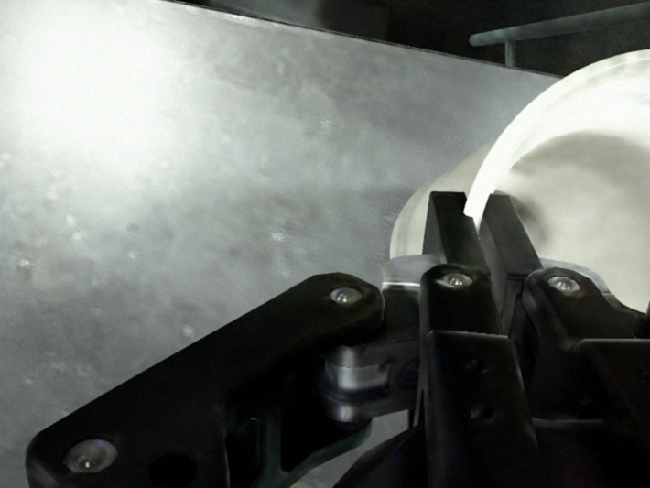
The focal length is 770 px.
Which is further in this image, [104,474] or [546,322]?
[546,322]

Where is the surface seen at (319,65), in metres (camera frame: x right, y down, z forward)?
(-0.003, -0.079, 0.341)

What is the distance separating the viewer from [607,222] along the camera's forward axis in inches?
9.70

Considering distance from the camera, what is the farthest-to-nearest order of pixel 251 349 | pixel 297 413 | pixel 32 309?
pixel 32 309, pixel 297 413, pixel 251 349

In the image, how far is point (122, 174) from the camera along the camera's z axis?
13.04 inches

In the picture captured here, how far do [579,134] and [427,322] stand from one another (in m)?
0.11

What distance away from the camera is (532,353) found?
0.420 ft

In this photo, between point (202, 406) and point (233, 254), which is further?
point (233, 254)

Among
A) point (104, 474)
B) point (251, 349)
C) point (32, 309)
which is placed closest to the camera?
point (104, 474)

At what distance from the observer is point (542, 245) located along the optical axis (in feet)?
0.96

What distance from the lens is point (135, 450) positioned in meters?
0.09

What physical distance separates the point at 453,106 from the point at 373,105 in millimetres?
36

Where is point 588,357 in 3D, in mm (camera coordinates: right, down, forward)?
(35, 15, 102)

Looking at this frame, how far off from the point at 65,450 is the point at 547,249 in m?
0.23

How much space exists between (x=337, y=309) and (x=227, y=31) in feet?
0.81

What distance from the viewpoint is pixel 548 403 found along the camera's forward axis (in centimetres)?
11.5

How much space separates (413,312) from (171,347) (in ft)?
0.74

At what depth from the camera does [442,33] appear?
52.97 inches

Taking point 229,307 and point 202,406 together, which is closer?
point 202,406

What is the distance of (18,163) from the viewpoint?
32.6 cm

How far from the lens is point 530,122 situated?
0.15 m

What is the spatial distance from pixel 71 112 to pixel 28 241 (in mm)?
58

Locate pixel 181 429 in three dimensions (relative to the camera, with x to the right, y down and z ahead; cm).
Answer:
(-1.7, 2.2, 9.1)
